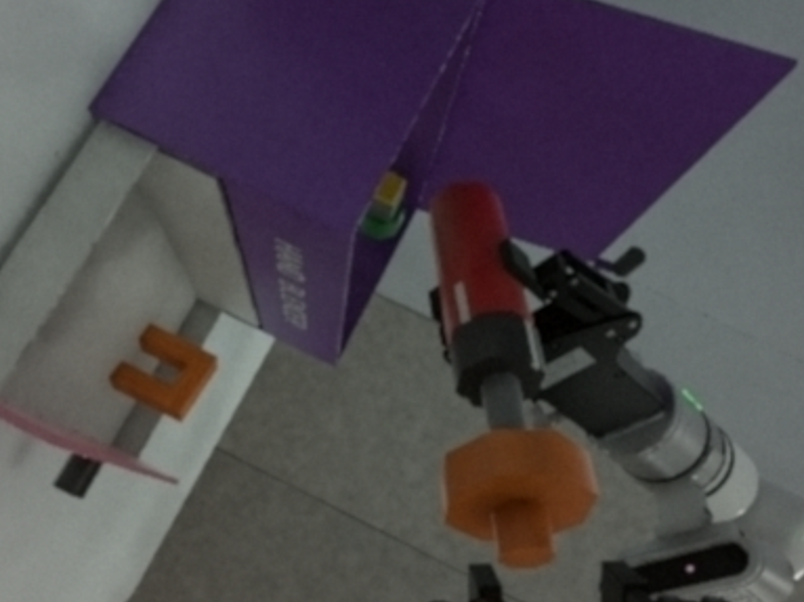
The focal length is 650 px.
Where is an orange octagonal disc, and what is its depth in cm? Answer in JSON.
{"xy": [540, 473], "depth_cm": 20.7}
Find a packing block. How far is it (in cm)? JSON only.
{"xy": [175, 405], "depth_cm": 38.4}
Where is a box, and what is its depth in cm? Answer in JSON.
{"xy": [252, 63], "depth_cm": 27.2}
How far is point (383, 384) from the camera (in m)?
1.190
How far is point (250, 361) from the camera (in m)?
0.784
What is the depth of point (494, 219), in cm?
30.2
